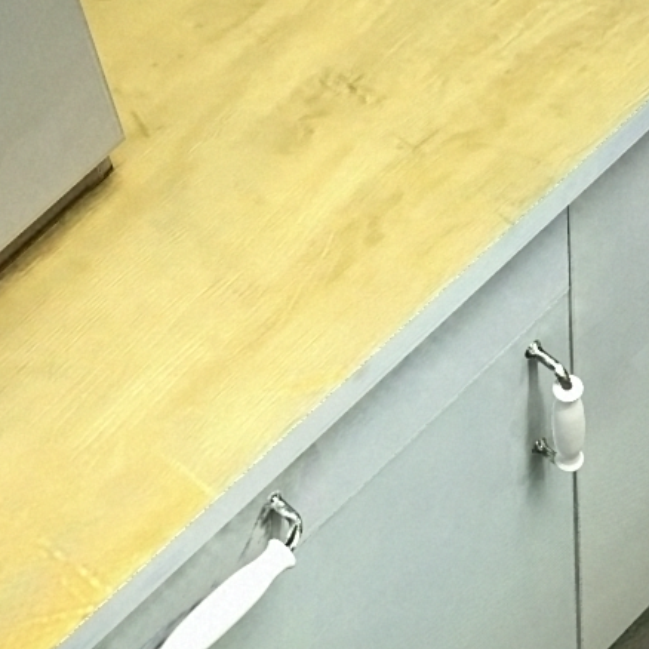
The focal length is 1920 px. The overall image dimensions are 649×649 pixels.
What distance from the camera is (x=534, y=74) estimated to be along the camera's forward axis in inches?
41.22

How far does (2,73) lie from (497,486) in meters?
0.507

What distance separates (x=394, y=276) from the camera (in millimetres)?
988

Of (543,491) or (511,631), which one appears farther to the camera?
(511,631)

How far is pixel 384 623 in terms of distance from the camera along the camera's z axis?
126.1cm

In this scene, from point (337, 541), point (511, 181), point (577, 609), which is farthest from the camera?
point (577, 609)

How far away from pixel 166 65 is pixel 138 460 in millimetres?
252

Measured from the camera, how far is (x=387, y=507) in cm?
115.1

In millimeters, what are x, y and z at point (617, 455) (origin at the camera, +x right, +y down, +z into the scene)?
(214, 96, 1404)

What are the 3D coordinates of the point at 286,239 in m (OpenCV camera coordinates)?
(-0.020, -0.045, 1.009)

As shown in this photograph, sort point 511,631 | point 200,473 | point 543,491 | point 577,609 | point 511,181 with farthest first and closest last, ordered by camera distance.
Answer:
1. point 577,609
2. point 511,631
3. point 543,491
4. point 511,181
5. point 200,473

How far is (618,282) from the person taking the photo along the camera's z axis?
1.211 m

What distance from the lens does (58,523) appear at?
3.067 ft

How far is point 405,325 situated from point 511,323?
166 mm

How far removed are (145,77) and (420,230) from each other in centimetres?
19.2

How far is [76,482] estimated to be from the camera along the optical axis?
3.104 feet

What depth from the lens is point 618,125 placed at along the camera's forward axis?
1.022 m

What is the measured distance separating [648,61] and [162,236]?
280 millimetres

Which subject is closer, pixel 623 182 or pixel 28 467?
pixel 28 467

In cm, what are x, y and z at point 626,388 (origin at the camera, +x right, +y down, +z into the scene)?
(21.0, 4.5, 133.5)

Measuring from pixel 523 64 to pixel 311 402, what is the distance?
0.236 m

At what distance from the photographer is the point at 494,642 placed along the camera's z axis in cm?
145.3

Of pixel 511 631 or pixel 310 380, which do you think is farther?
pixel 511 631
